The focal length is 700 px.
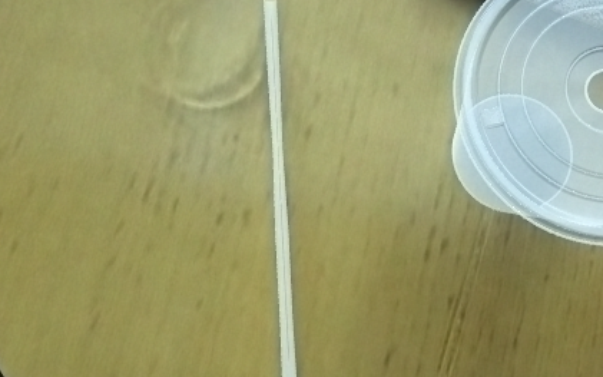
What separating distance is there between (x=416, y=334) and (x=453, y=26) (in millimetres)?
154

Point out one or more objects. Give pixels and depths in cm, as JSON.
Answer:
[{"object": "long thin white strip", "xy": [285, 268], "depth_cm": 33.4}]

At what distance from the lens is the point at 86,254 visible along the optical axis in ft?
1.13

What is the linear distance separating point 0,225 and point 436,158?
0.21m

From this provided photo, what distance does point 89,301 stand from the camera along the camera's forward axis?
343 mm

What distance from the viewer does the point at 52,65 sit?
14.06 inches

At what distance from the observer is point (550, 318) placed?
33.3cm

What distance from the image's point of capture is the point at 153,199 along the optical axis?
0.35m

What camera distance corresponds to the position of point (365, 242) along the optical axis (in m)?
0.34

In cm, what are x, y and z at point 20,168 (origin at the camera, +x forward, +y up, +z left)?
(35.2, 1.0, 13.8)

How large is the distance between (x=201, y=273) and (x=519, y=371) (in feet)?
0.52

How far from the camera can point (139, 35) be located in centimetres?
35.7

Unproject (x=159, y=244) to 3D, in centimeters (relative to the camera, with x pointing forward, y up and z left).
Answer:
(34.5, -2.7, 6.8)

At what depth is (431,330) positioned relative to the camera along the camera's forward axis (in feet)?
1.10

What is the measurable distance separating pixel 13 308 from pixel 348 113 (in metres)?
0.19
